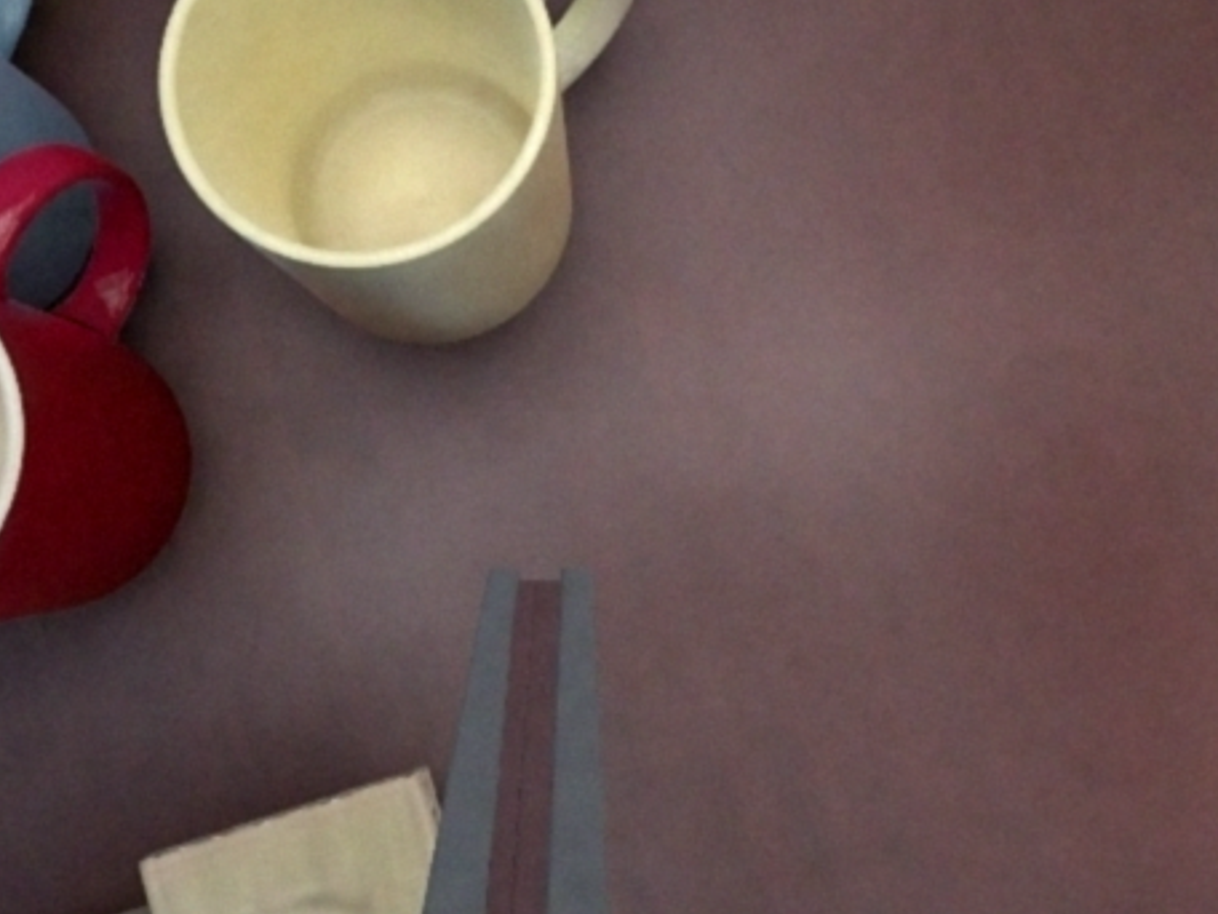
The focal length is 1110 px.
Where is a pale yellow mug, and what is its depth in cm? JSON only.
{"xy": [388, 49], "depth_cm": 30.0}
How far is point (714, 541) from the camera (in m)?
0.31
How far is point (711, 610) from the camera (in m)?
0.31
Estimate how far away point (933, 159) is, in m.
0.32
